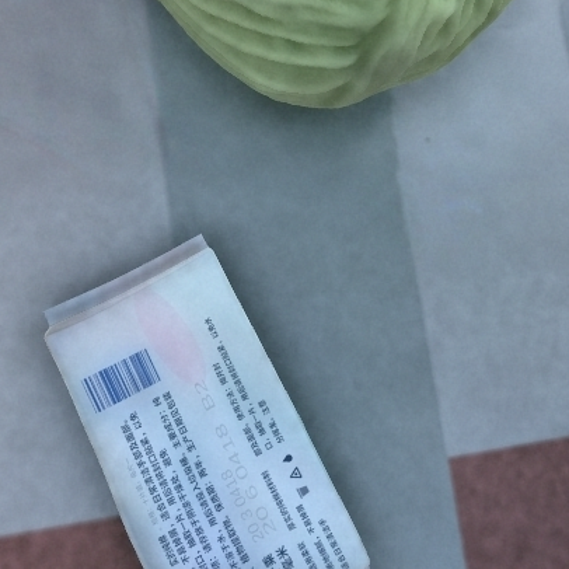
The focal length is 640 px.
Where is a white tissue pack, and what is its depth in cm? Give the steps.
Position in the image: (213, 467)
Edge pixels: (109, 487), (290, 398)
Apparent size = sqrt((290 - 109)^2 + (487 - 398)^2) = 202 px
Real size: about 4.3 cm
Distance from the camera = focal length * real size / apparent size = 640 * 4.3 / 202 = 13.6 cm
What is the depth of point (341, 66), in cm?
13.3
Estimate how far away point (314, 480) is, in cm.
14.2
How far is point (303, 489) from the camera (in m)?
0.141
